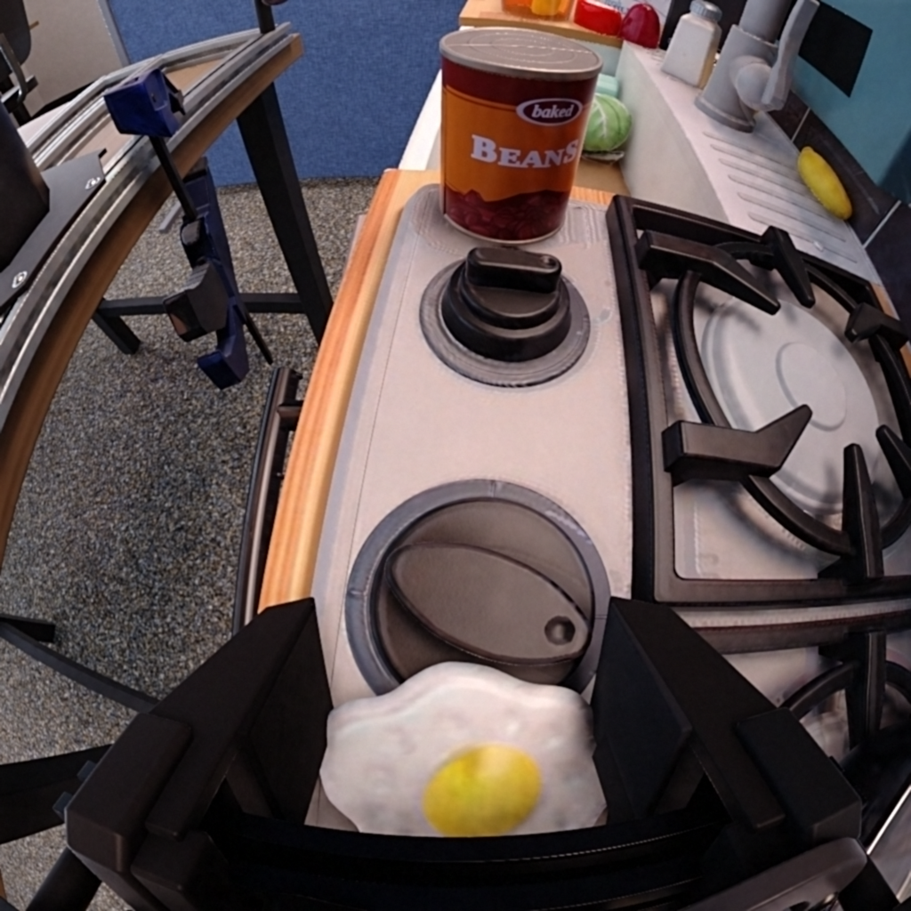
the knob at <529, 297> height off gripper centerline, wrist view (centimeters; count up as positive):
7
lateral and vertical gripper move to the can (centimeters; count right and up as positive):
2, 12
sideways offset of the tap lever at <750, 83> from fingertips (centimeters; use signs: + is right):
18
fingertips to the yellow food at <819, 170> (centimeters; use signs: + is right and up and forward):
23, 19, 15
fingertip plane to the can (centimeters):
4
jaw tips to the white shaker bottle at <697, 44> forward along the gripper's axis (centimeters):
21
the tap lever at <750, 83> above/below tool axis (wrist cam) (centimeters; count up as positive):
24
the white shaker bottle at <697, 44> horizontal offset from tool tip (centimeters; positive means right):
19
